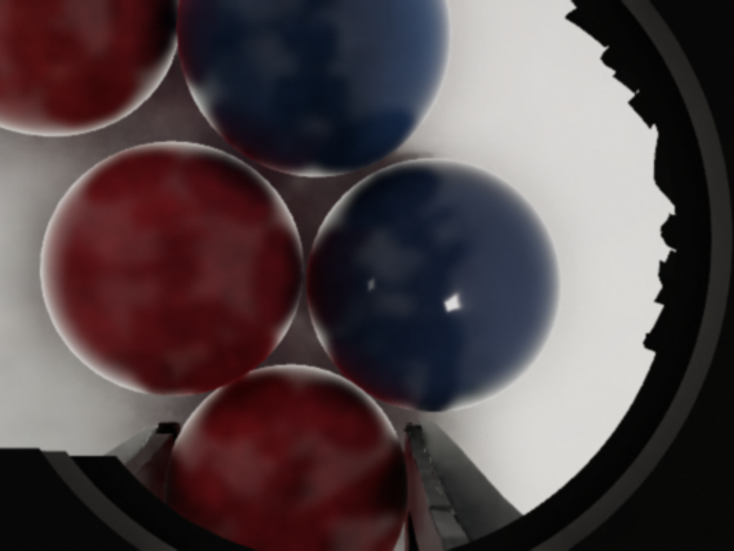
* **est. distance the spot at pixel (87,347) to the red ball @ (203,273):** 1.8 centimetres
* **the dark blue ball @ (439,323) depth (from camera):** 7.9 centimetres
* **camera depth of the red ball @ (203,273):** 7.9 centimetres
* **point-to-point distance the dark blue ball @ (439,323)–the spot at pixel (163,219):** 3.5 centimetres
* **the spot at pixel (160,321) to the spot at pixel (413,353) dist:** 3.0 centimetres
* **the spot at pixel (87,347) observed depth:** 8.2 centimetres
* **the spot at pixel (357,309) → the spot at pixel (229,412) length:** 2.4 centimetres
